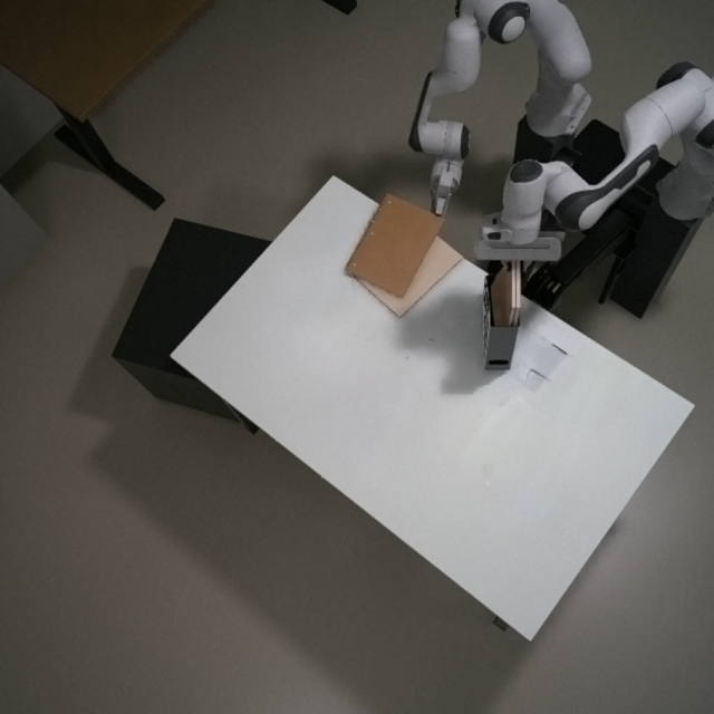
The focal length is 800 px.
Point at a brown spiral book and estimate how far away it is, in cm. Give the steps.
Location: (387, 250)
Endpoints: (372, 284), (416, 205)
Span in the image = √((416 - 372)² + (284 - 205)²) = 90 px
Real span ≈ 26.8 cm
Depth = focal length × real span / span in the image = 800 × 26.8 / 90 = 238.2 cm
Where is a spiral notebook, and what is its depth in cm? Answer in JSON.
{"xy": [434, 264], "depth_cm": 234.9}
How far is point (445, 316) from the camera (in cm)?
229.6
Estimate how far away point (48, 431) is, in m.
3.10
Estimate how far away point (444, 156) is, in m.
2.37
